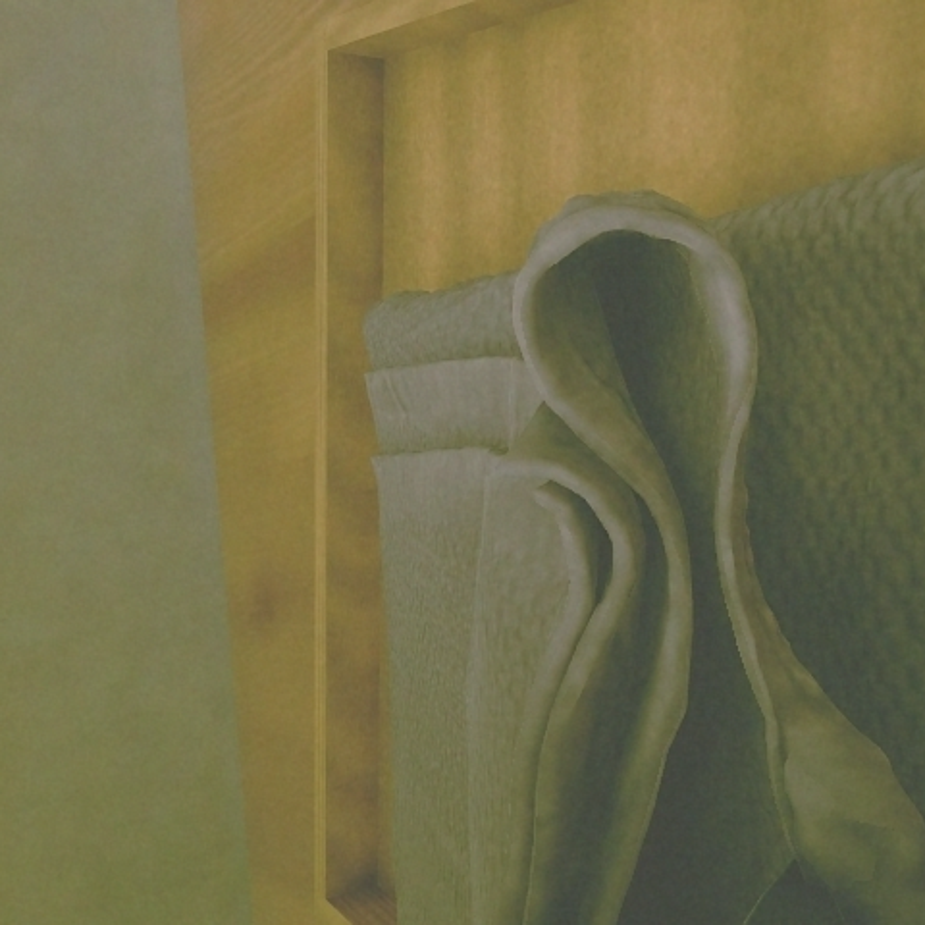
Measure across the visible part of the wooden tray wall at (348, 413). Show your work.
Physical size ≈ 24.4 cm
Edge pixels: (346, 893), (350, 54)
Size in the image = √((350 − 346)² + (893 − 54)²) = 839 px
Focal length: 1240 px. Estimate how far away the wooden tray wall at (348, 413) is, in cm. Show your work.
Depth = focal length × physical size ÷ size in the image = 1240 × 24.4 ÷ 839 = 36.1 cm
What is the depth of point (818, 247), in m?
0.197
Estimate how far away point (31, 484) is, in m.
0.500
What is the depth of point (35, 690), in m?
0.496
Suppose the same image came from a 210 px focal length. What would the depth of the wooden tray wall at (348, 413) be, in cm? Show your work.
Depth = focal length × physical size ÷ size in the image = 210 × 24.4 ÷ 839 = 6.1 cm
